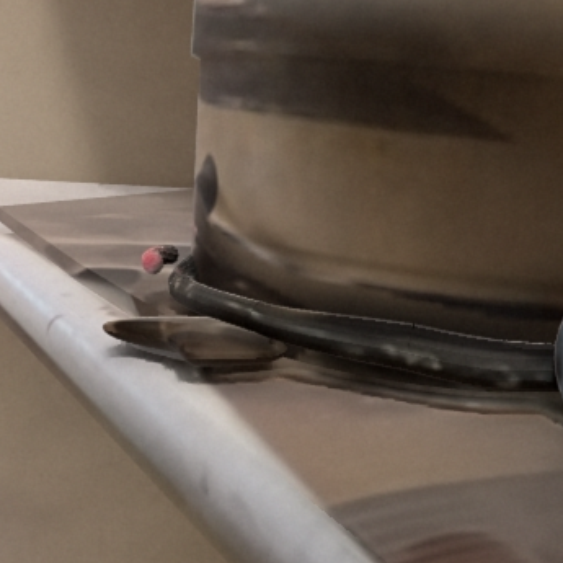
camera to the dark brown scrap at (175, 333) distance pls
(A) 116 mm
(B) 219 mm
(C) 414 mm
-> B
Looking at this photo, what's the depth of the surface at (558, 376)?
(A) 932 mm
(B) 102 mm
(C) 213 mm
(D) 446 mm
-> C
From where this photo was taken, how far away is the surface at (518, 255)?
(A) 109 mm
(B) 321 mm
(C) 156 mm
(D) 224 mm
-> D
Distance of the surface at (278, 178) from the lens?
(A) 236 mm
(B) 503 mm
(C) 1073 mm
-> A
